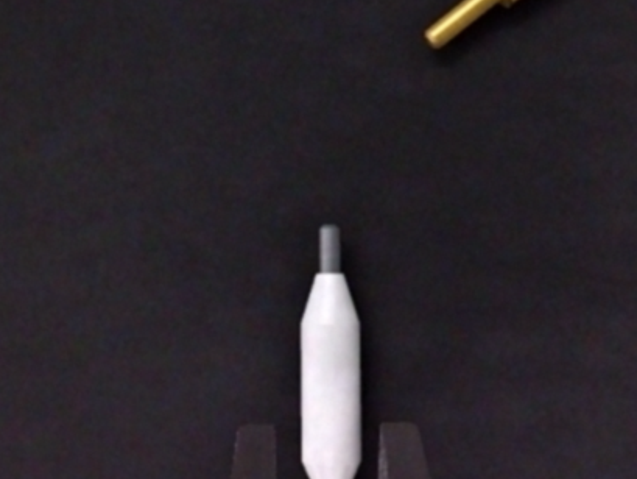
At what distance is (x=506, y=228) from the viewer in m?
0.21

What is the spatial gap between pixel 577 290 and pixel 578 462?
1.55 inches

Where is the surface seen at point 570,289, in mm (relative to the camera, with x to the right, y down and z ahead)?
(59, 12, 206)

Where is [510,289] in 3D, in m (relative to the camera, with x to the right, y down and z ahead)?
(0.045, 0.012, 0.206)

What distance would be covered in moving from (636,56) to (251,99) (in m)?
0.09

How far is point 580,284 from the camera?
0.677 ft

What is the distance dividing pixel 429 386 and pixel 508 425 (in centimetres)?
2.0

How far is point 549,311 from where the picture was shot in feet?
0.68

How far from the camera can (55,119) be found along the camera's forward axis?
0.674 feet

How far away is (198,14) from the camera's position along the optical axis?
207mm

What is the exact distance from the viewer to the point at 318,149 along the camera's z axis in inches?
8.12

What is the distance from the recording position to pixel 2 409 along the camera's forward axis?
203 mm

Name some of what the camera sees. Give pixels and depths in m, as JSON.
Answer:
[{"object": "spindle", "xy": [338, 432], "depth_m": 0.191}]

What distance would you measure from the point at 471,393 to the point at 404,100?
0.07 meters

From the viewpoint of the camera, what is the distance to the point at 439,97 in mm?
207
